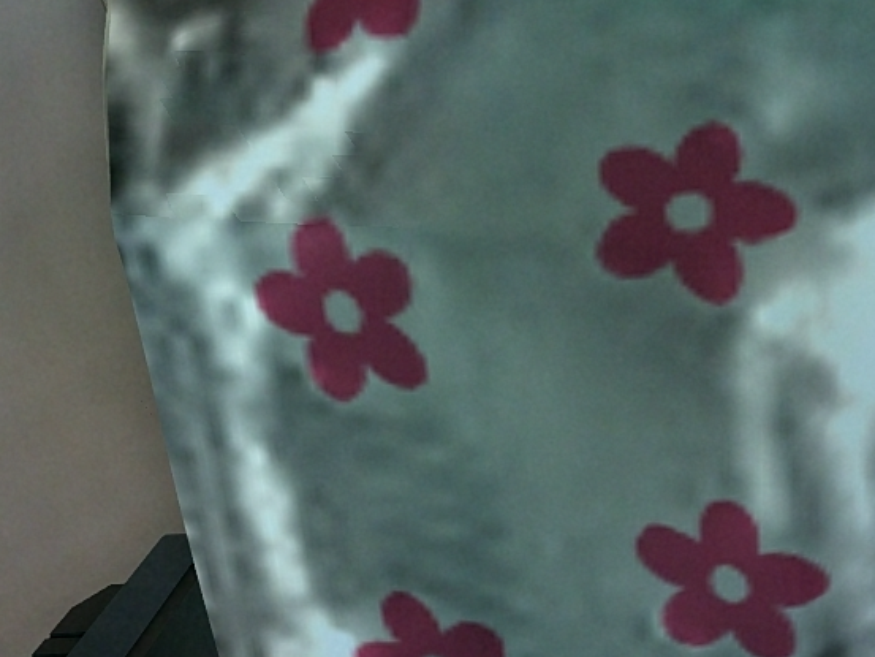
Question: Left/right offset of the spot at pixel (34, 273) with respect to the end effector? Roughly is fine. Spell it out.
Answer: left seven centimetres

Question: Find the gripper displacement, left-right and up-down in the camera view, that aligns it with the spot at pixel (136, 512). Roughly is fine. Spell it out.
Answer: left six centimetres / up zero centimetres

